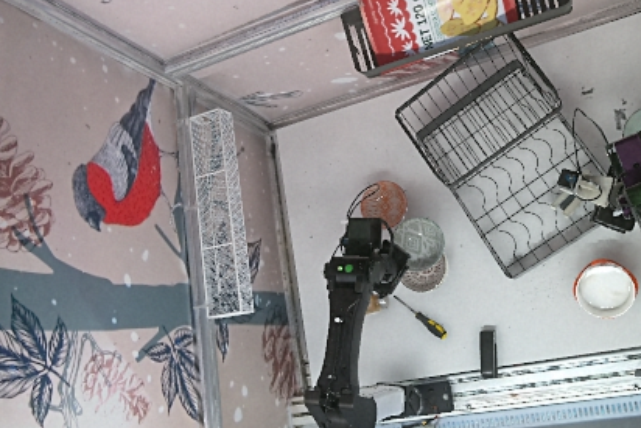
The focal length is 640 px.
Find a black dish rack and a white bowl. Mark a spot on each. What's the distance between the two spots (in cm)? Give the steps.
Black dish rack: at (497, 80), depth ~ 145.4 cm
White bowl: at (599, 301), depth ~ 130.9 cm
Difference in the image plane ~ 52.1 cm
Depth difference = 145.4 - 130.9 = 14.5 cm
Straight-line distance = sqrt(difference in the image plane**2 + depth difference**2) = sqrt(52.1**2 + 14.5**2) = 54.1 cm
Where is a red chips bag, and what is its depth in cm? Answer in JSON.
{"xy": [456, 3], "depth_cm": 111.1}
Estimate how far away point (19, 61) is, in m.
1.031
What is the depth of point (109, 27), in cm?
119.9
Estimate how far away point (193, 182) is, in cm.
135.2
